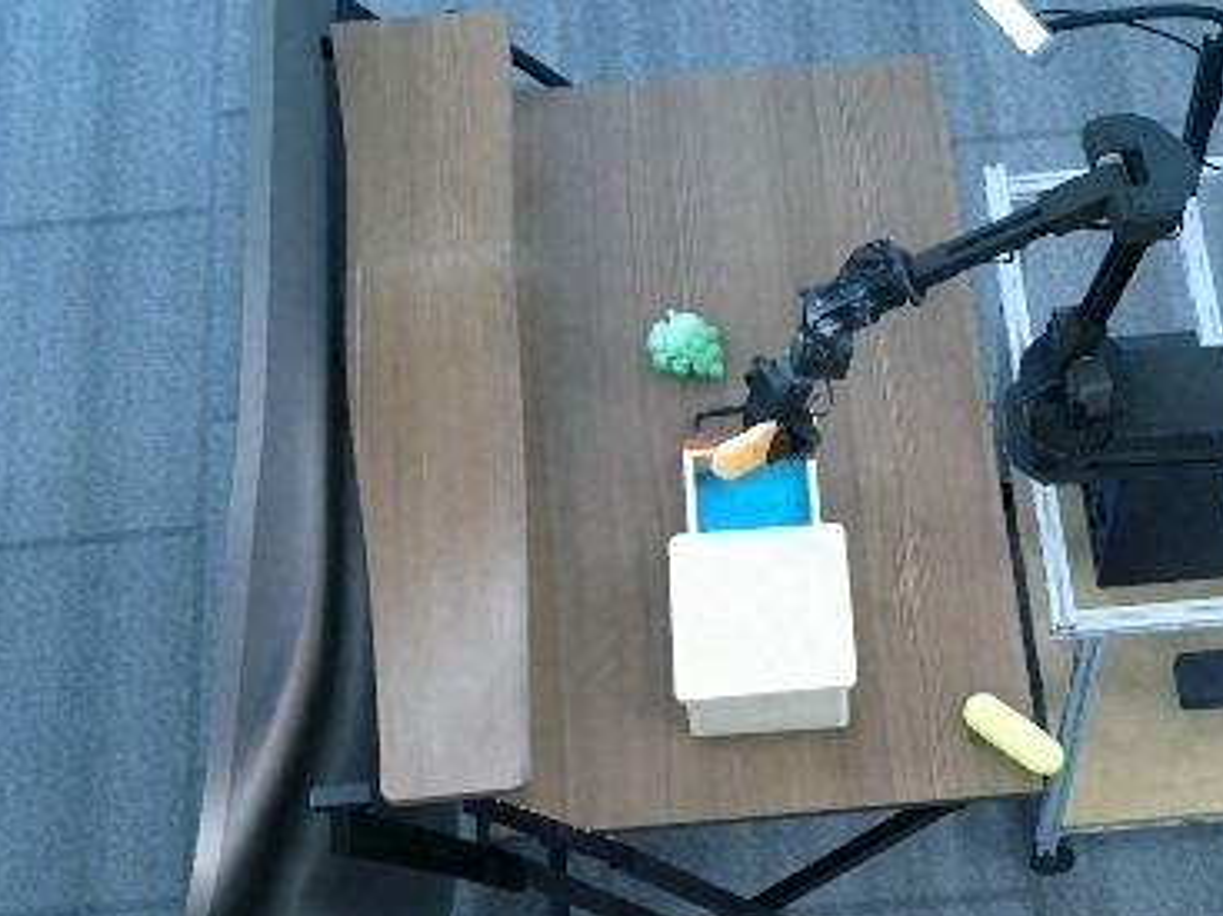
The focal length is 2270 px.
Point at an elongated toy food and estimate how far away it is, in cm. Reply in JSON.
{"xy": [728, 461], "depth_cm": 193.3}
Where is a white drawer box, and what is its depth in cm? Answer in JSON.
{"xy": [784, 607], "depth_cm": 191.5}
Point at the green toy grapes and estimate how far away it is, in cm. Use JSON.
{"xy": [691, 348], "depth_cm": 212.3}
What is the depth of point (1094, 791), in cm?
251.5
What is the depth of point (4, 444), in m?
2.991
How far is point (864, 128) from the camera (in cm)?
226.6
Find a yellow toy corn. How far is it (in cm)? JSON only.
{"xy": [1014, 731], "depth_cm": 193.1}
